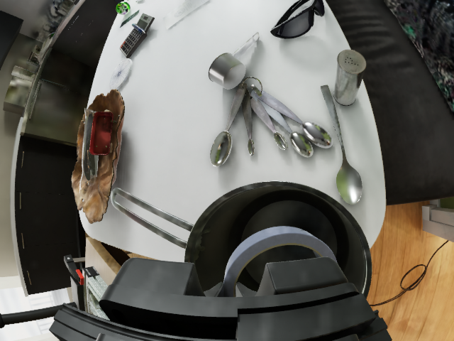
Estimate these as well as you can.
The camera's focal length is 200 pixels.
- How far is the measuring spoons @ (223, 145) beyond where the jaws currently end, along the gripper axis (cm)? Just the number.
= 18.3
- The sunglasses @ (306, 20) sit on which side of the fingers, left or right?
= right
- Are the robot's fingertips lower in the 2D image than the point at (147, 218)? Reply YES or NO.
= YES
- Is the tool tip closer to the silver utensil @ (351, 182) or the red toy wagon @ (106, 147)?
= silver utensil
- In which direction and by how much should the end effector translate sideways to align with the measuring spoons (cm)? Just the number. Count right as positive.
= -0.9
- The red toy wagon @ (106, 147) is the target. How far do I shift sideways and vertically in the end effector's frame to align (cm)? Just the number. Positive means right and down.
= -27.6, -6.5
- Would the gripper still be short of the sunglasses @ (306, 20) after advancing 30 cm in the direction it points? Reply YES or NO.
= NO
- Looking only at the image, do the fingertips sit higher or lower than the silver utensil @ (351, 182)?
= lower
